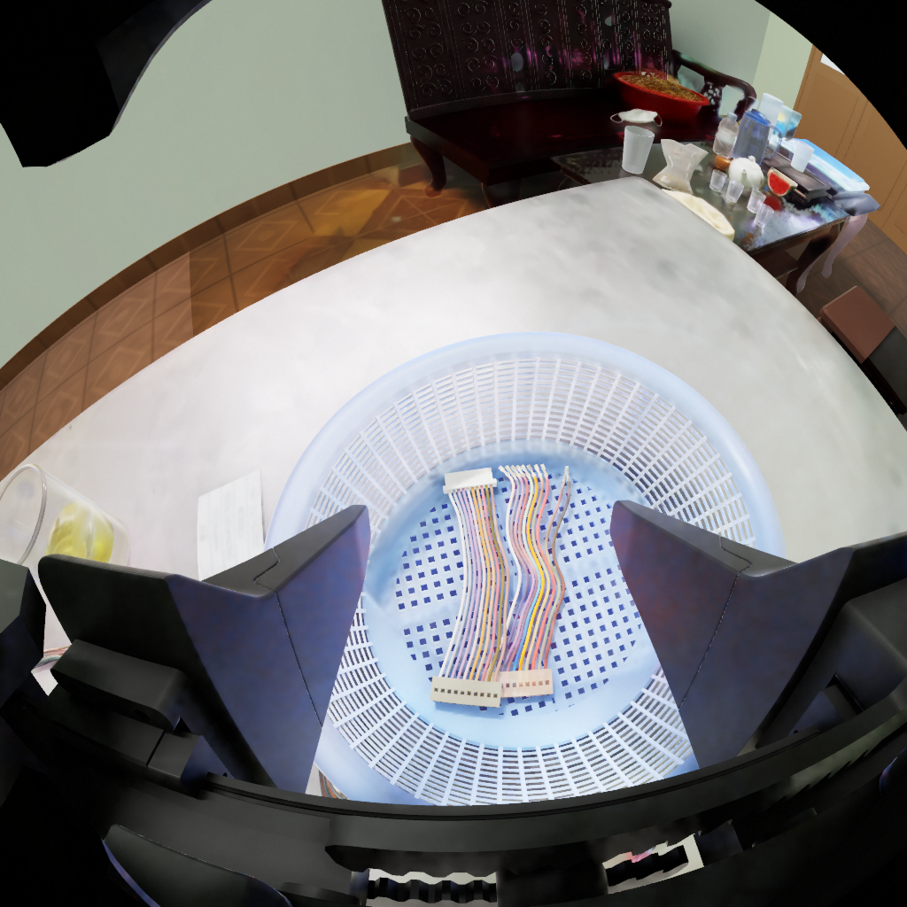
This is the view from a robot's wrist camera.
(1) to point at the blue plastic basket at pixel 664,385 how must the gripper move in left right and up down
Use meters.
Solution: right by 0.073, up by 0.029
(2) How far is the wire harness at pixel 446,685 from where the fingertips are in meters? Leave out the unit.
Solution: 0.074
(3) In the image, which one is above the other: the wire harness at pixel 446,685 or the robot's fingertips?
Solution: the robot's fingertips
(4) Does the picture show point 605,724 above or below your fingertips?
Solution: below
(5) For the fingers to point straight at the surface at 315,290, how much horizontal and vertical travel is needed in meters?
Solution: left by 0.101, up by 0.071
